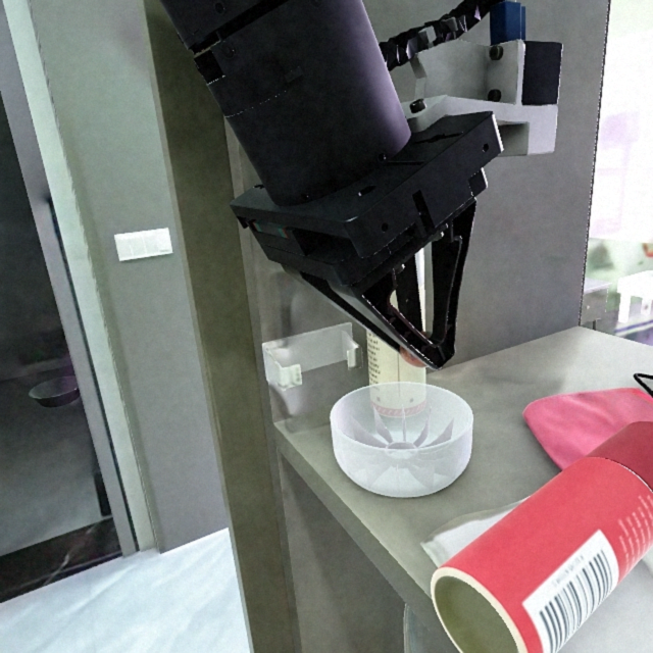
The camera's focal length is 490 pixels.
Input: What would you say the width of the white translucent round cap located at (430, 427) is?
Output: 6.5 centimeters.
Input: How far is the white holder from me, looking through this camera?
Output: 29.3 centimeters.
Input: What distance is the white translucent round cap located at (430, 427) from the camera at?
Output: 27.4 centimeters.
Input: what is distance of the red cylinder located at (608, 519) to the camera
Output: 15.7 centimeters.
